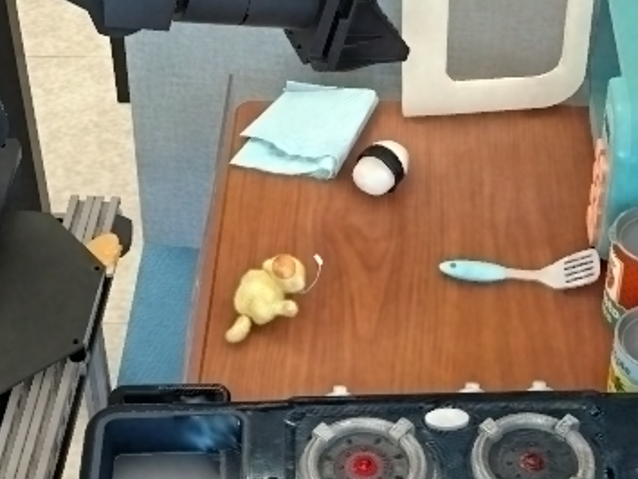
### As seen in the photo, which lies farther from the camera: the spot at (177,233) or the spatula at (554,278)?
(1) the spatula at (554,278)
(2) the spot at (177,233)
2

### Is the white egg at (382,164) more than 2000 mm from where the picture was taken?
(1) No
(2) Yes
1

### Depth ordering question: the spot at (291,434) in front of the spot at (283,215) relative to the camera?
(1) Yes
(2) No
1

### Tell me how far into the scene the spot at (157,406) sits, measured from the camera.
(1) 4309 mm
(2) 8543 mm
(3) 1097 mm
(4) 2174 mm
3

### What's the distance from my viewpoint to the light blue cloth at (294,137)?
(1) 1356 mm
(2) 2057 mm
1

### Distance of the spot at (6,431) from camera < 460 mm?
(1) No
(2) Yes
1

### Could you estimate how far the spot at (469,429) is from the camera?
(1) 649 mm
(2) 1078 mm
2

